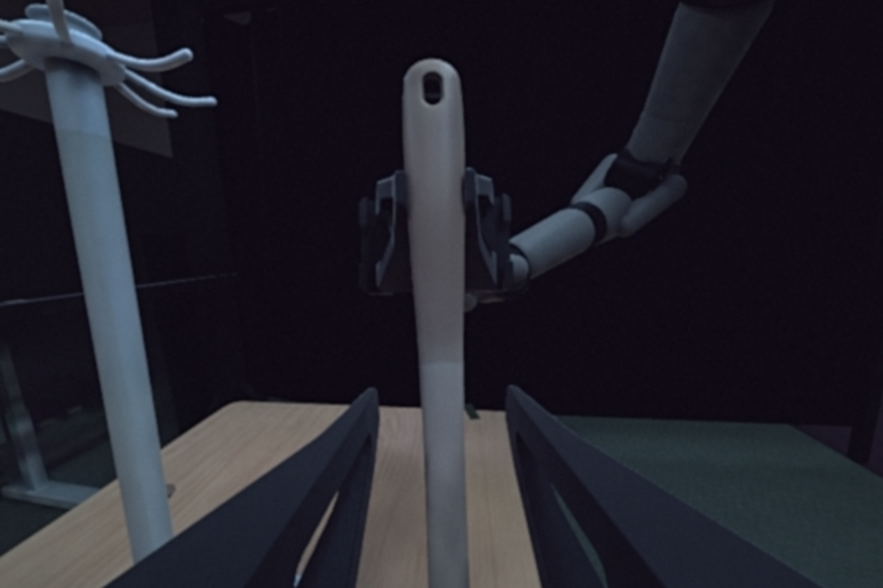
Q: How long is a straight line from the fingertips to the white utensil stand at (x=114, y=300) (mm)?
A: 177 millimeters
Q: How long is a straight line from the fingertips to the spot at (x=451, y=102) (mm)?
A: 118 millimeters
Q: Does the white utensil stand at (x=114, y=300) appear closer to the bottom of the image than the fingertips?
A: no
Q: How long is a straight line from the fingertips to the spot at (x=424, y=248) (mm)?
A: 56 millimeters
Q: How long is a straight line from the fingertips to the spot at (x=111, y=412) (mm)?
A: 181 millimeters
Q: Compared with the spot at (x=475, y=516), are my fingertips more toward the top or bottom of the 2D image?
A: top
